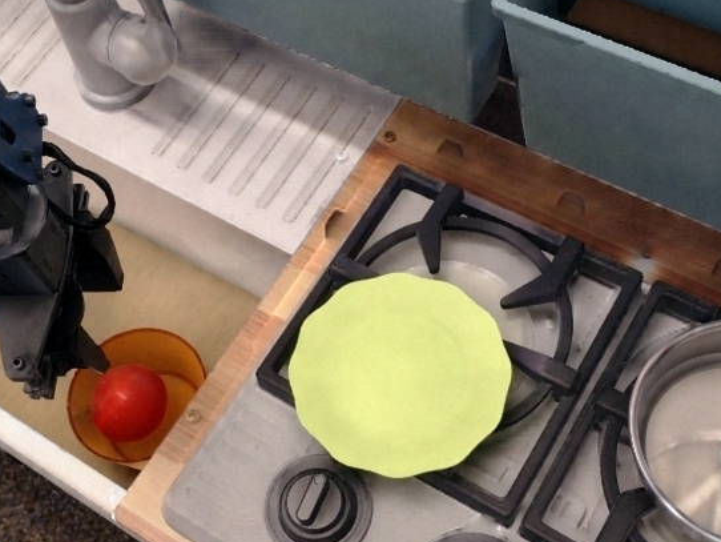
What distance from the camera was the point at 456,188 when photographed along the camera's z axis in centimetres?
50.0

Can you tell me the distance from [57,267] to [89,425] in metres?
0.193

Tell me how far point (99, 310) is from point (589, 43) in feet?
1.242

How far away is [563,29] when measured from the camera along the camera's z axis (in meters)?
0.367

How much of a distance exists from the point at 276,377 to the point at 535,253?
0.138m

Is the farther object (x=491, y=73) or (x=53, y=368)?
(x=491, y=73)

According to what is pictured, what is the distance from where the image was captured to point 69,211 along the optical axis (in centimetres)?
41.5

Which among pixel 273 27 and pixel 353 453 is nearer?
pixel 353 453

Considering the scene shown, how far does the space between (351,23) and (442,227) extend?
10.8 centimetres

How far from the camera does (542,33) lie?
373 mm

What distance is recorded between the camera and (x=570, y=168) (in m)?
0.535

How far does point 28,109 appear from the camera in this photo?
356 millimetres

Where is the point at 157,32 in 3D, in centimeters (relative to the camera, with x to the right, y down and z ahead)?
(-10.8, -12.7, 53.1)

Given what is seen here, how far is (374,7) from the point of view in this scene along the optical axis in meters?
0.434

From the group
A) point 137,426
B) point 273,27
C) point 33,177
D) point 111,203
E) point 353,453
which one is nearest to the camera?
point 33,177

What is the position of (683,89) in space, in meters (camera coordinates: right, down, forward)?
(0.115, -0.064, 0.364)

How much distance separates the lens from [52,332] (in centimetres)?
40.0

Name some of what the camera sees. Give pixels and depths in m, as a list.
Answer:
- red tomato (137, 398): 0.547 m
- tap lever (131, 40): 0.528 m
- yellow green plate (385, 358): 0.454 m
